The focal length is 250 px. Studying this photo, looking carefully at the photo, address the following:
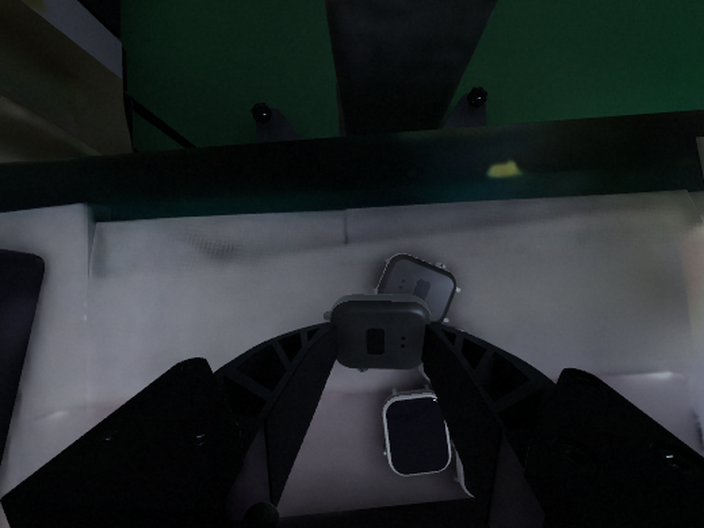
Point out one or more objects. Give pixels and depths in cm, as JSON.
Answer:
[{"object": "dark-screened watch", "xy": [412, 409], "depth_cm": 14.2}]

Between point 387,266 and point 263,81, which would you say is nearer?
point 387,266

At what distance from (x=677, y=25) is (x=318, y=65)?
139.1 centimetres

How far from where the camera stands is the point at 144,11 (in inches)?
41.41

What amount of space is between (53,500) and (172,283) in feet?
0.517

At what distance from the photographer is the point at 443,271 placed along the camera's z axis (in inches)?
5.79

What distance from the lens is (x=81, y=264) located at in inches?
6.94

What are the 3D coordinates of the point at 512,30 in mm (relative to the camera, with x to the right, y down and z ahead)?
(627, -901, 938)

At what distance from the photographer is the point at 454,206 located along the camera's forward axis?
0.551 ft

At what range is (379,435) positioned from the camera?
0.155 m

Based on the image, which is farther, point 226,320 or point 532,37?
point 532,37

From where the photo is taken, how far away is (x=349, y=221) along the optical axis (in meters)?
0.171

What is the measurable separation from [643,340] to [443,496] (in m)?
0.158

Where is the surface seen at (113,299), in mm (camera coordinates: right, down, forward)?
(-151, 23, 173)

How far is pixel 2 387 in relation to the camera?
166 millimetres

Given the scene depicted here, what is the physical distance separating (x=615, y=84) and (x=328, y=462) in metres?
1.496

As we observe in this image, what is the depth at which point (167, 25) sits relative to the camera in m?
1.041

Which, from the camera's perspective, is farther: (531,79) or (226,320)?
(531,79)
